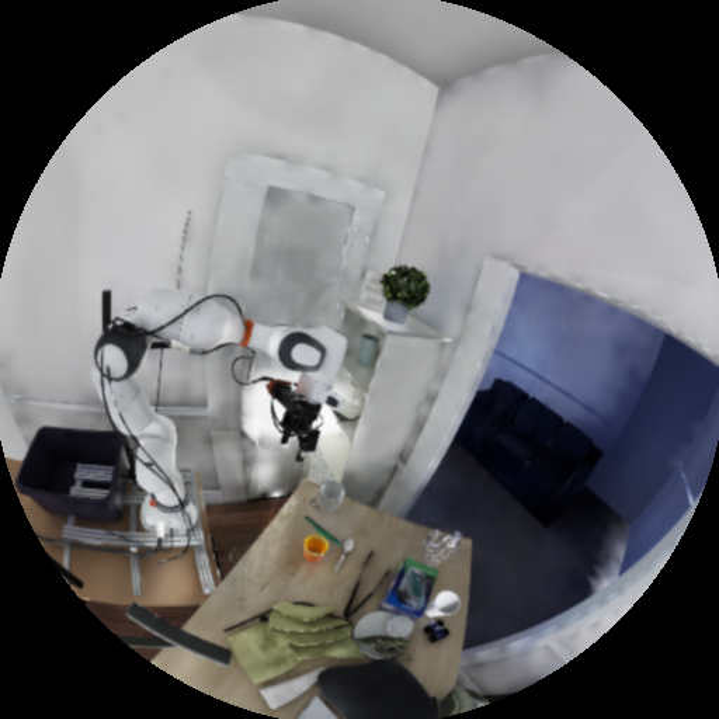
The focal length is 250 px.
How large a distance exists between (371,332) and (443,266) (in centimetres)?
45.9

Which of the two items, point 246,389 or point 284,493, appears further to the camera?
point 284,493

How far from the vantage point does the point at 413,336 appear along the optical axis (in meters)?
0.853

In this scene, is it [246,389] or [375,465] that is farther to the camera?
[246,389]

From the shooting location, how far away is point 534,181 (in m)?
0.587

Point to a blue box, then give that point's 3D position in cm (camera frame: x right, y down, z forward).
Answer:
(406, 600), at (13.9, 71.0, 49.9)

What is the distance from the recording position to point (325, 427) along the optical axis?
136.5cm

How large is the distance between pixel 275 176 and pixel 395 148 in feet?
2.149

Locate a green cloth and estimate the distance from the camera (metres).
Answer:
(341, 643), 0.368 metres

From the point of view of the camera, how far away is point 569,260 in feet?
1.771

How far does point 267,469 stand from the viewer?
1596 millimetres

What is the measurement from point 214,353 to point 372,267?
917mm

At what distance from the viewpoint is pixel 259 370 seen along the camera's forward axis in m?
1.258

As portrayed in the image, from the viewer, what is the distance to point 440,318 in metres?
1.042

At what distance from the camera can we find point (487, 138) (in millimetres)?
704

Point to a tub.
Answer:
(93, 441)

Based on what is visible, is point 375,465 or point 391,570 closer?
point 391,570

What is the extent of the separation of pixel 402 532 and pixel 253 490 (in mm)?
1288

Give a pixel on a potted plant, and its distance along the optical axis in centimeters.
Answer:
(398, 308), 89.4 centimeters

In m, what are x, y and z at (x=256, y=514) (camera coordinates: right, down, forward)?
(-0.775, 1.165, 1.550)

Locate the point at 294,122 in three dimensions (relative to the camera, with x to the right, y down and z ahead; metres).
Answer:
(-0.294, -1.067, 0.763)
